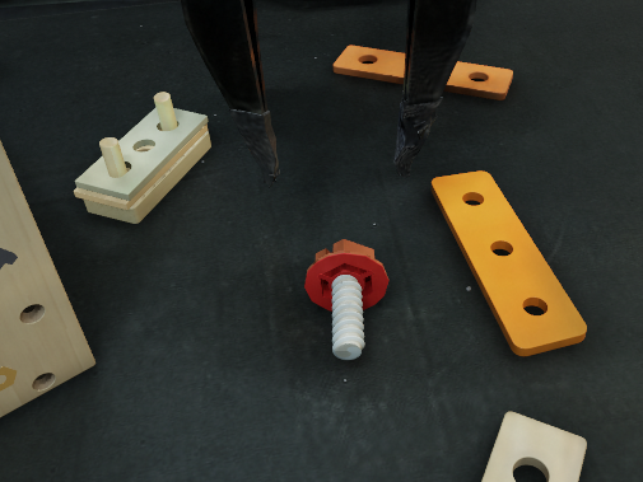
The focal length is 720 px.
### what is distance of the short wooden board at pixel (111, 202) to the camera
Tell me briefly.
Somewhere near 345 millimeters.

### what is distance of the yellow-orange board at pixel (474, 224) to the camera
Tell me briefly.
Somewhere near 329 millimeters.

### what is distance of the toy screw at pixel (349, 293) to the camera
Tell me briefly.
Somewhere near 281 millimeters.

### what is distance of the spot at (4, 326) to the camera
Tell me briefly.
Somewhere near 255 millimeters.

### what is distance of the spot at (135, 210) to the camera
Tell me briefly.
Somewhere near 347 millimeters.

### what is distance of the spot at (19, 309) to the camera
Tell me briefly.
Somewhere near 255 millimeters.

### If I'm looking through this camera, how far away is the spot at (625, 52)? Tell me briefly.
The spot at (625, 52) sits about 450 millimeters away.

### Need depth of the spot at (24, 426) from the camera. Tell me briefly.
274 millimeters from the camera.

